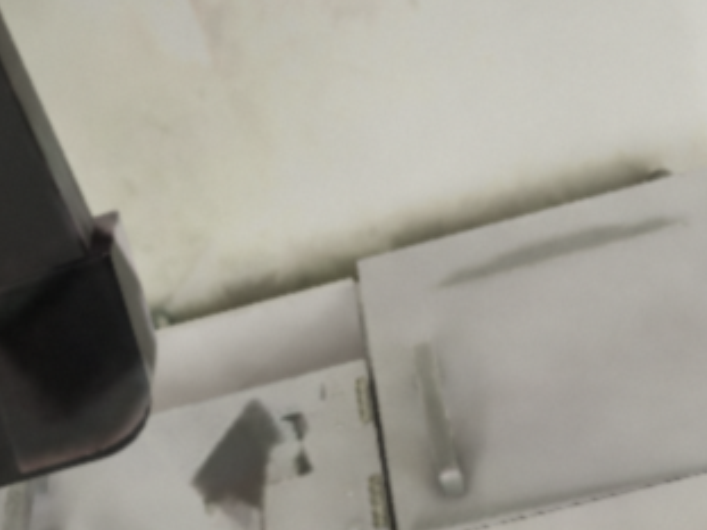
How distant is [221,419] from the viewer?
1047 millimetres

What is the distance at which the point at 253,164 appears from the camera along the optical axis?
1203 mm

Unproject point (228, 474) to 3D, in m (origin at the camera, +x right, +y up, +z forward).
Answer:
(-0.072, -0.120, 0.999)

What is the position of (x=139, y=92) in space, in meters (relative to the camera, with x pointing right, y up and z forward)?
(-0.143, 0.116, 1.168)

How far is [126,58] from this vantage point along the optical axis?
1.155 metres

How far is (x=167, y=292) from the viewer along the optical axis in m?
1.248

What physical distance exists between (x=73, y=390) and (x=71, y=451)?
0.051 ft

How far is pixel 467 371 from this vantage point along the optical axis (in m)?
1.021

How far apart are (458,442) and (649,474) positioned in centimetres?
11.3

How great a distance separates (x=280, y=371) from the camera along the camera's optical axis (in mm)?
1186

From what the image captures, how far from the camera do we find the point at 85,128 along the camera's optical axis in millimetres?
1178

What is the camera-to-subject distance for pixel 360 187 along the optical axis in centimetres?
121.8

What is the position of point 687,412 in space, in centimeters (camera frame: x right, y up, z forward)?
(17.7, -7.9, 93.8)

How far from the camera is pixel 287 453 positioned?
100.1 centimetres
